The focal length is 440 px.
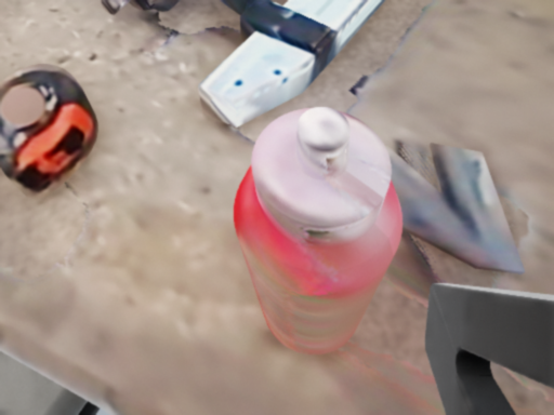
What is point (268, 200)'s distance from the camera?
4.96 inches

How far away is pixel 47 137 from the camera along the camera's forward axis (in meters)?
0.293

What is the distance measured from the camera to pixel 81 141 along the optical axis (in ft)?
1.018

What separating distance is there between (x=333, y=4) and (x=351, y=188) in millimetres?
288

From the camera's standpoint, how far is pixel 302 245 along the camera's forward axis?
0.456 ft

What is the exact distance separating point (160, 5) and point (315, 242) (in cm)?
32.4

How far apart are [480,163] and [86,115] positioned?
289 millimetres

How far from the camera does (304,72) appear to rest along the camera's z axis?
33.9 centimetres

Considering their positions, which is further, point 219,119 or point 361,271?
point 219,119

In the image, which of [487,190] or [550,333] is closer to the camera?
[550,333]

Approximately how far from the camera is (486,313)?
64mm

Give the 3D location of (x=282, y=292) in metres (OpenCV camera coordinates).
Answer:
(0.002, 0.030, 0.157)

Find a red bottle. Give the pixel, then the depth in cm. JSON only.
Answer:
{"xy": [326, 302], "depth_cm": 15.7}

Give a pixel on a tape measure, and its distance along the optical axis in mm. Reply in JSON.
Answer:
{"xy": [61, 136], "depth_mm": 295}

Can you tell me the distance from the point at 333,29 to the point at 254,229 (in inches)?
10.20

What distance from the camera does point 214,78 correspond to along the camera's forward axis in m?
0.322

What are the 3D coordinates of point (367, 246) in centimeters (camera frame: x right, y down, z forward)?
(2.9, 1.3, 14.2)

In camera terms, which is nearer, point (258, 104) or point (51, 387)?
point (258, 104)

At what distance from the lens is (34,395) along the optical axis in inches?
33.92
